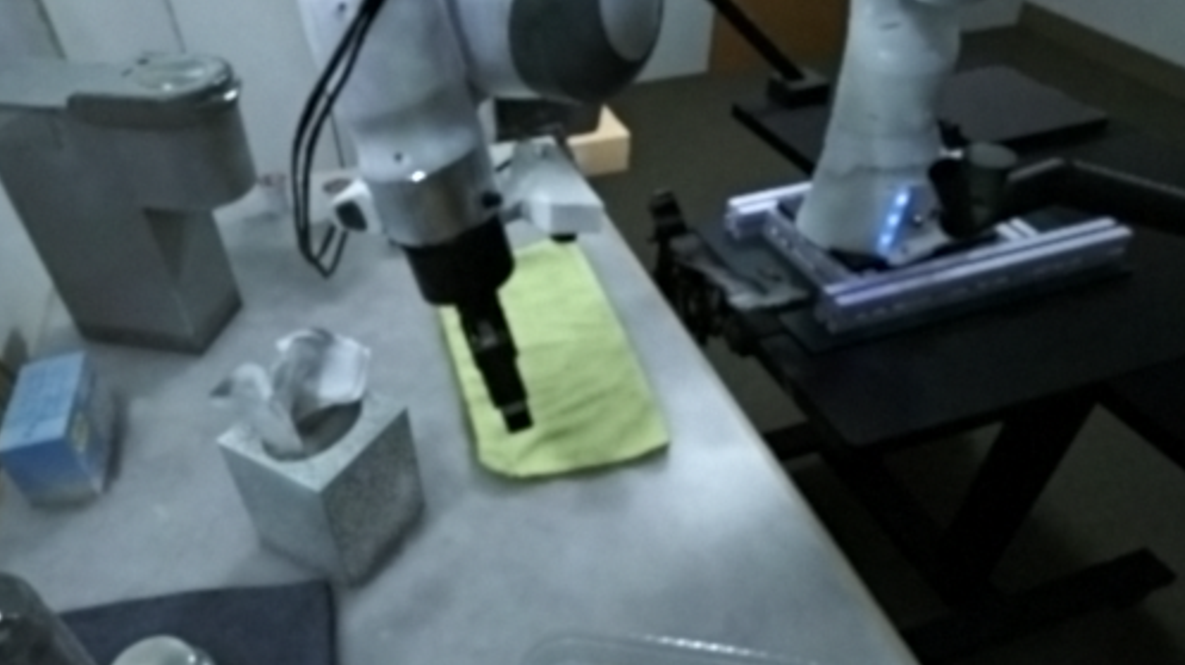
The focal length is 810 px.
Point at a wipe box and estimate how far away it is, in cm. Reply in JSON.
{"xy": [318, 496], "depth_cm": 61.8}
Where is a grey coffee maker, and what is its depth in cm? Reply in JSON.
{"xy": [67, 175], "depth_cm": 80.9}
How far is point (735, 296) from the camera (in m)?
0.94
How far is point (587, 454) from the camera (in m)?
0.79
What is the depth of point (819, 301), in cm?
98.5
